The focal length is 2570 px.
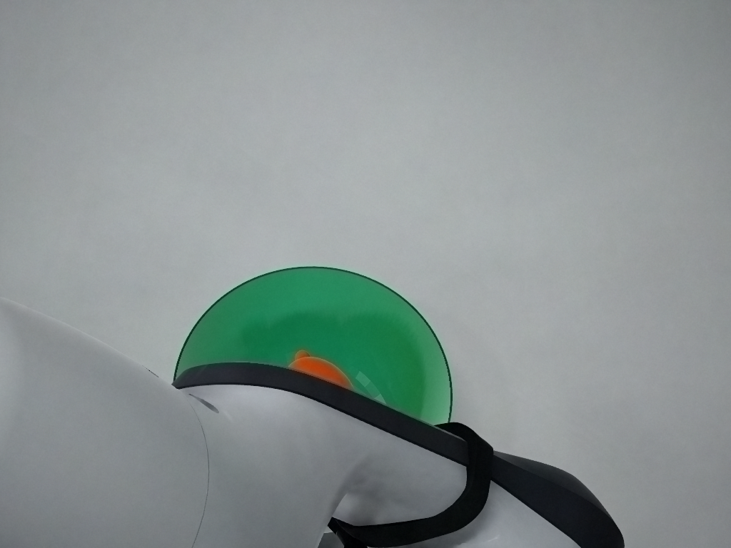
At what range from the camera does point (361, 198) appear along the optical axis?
5.002ft

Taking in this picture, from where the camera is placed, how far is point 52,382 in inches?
31.03

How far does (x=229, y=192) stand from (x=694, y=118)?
28.4 cm

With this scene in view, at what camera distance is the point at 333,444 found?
3.036ft

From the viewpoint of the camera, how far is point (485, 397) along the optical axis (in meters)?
1.472

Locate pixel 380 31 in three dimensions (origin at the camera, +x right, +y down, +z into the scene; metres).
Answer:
(0.009, -0.149, 1.573)

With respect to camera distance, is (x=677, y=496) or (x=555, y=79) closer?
(x=677, y=496)

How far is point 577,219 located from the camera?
4.992ft

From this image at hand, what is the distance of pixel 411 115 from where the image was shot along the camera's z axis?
1549 millimetres

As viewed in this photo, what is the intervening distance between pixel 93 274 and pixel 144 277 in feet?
0.099

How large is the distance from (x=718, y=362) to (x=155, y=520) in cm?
72.6

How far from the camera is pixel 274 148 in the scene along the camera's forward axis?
5.043 feet

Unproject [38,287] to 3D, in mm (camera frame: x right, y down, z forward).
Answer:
(-190, 8, 1495)

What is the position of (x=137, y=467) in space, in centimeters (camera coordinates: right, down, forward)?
(-7.1, 6.1, 80.6)

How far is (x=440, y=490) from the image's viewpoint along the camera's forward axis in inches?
39.30

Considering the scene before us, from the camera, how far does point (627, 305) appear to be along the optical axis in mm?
1499

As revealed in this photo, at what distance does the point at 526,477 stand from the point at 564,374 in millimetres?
441

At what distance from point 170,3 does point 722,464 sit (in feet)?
1.442

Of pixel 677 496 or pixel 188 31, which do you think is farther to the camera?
pixel 188 31

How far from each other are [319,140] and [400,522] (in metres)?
0.555
